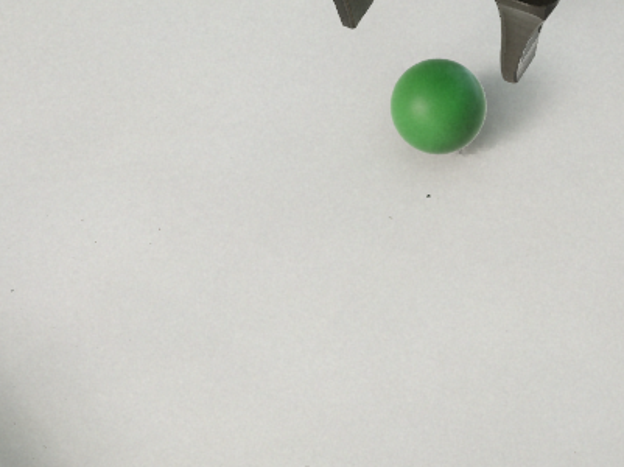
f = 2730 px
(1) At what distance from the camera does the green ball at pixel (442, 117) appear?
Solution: 122.3cm
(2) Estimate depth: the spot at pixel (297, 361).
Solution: 118.4cm
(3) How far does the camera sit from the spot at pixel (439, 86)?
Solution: 122.4cm
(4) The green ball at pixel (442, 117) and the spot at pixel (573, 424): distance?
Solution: 15.9cm
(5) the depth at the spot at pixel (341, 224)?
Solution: 123.3cm
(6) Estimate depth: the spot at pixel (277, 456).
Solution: 115.2cm
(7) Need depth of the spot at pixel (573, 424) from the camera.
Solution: 115.1cm
